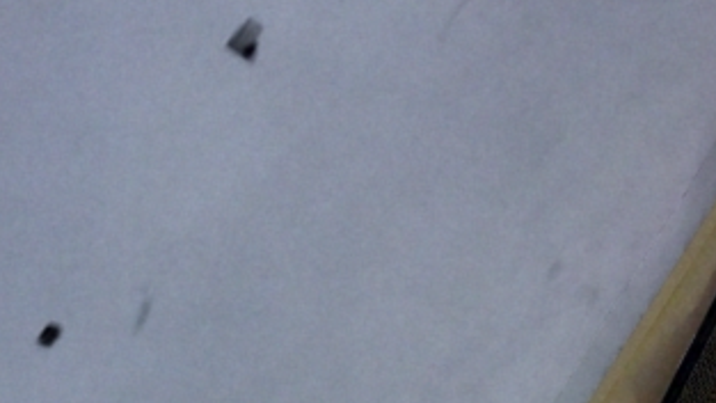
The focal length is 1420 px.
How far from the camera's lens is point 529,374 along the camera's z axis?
2.123 feet

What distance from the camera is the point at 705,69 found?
2.059ft

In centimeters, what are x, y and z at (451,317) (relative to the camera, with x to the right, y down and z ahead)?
(3.7, 4.5, 55.9)

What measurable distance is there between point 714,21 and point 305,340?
24.7 centimetres

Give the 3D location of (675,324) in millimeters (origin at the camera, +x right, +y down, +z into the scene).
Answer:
(159, 62, 701)

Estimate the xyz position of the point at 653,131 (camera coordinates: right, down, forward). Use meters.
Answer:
(0.130, -0.031, 0.617)

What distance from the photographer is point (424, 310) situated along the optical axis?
0.539m

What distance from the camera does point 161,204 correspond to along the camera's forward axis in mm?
395

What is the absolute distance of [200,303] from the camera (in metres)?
0.430

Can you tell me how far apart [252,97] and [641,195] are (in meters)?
0.291

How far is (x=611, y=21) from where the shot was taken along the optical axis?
0.537 metres

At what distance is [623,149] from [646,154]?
2.5 cm

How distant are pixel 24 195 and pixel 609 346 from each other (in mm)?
416

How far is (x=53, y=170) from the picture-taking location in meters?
0.358

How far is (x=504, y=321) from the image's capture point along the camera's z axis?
0.598 meters

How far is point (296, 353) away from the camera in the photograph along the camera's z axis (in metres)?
0.485
